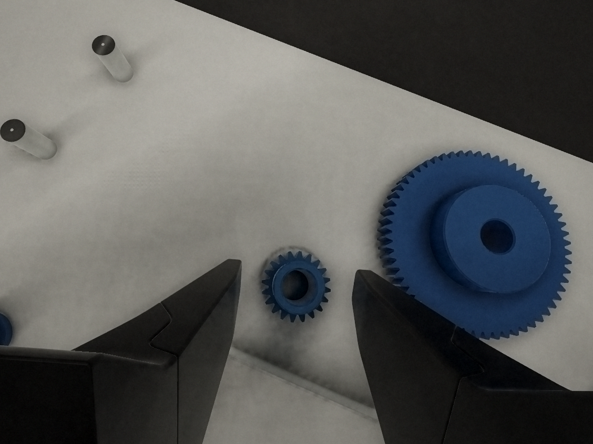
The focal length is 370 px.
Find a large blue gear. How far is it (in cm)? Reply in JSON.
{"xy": [513, 256], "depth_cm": 11.3}
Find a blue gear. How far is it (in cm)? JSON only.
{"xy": [285, 306], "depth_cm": 10.8}
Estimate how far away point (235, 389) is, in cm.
10.8
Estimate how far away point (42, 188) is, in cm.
13.3
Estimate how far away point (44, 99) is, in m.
0.141
